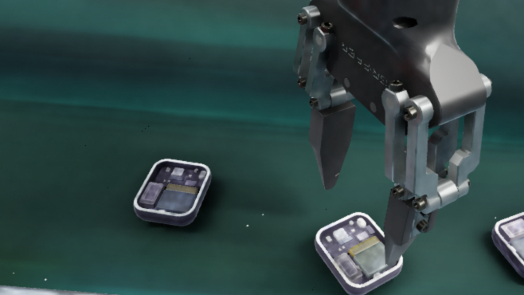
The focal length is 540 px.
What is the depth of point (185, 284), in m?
0.29
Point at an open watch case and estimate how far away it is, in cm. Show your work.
Pixel: (170, 182)
Endpoints: (141, 187), (203, 196)
Span in the image = √((203 - 141)² + (196 - 187)²) = 63 px
Real span ≈ 3.9 cm
Depth = focal length · real span / span in the image = 540 · 3.9 / 63 = 33.4 cm
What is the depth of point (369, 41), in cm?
21.9
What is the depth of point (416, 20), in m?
0.20
